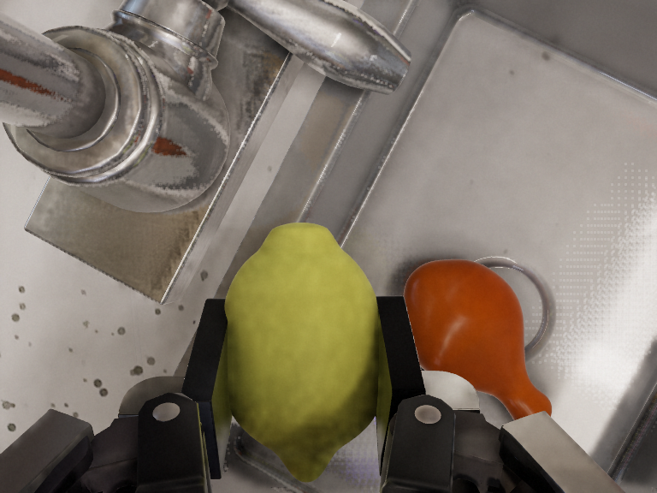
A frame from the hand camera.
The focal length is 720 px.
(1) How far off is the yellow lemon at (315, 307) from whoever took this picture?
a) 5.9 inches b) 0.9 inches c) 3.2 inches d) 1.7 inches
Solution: a) 5.9 inches
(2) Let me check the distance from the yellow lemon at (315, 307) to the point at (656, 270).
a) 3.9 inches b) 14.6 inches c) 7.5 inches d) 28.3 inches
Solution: c) 7.5 inches
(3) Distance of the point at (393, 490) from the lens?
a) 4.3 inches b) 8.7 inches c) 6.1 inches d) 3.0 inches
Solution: a) 4.3 inches
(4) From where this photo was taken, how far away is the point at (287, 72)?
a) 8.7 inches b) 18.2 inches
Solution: a) 8.7 inches
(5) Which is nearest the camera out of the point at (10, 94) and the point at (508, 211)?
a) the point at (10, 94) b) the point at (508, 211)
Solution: a) the point at (10, 94)
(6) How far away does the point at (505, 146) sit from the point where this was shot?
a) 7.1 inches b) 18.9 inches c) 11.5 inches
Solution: c) 11.5 inches
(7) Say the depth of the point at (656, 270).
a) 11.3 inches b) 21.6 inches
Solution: a) 11.3 inches
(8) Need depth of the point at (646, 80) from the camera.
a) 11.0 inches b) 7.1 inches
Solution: a) 11.0 inches
